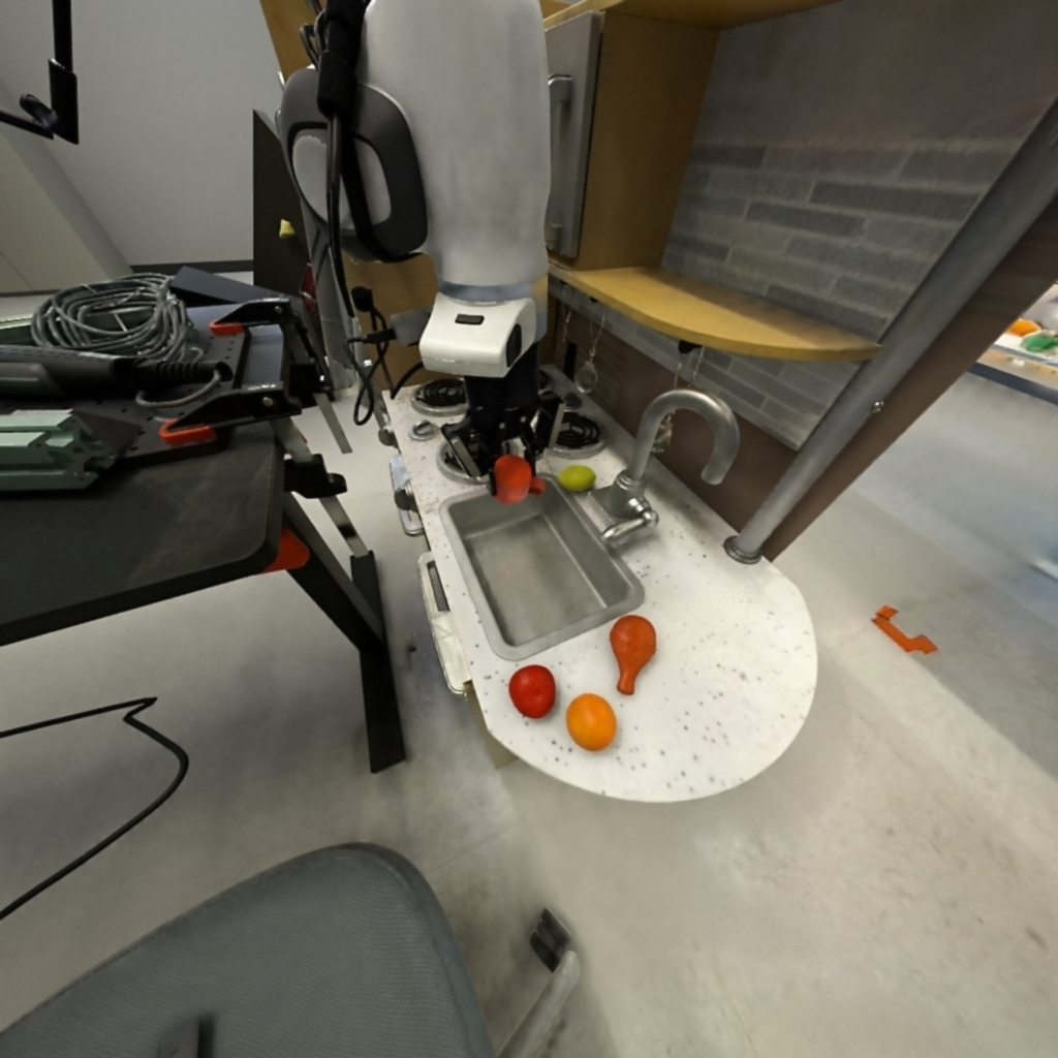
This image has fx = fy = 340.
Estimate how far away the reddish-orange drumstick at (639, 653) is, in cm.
32.4
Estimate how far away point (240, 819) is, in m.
0.68
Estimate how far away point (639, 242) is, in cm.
38.7
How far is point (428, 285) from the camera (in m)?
0.59
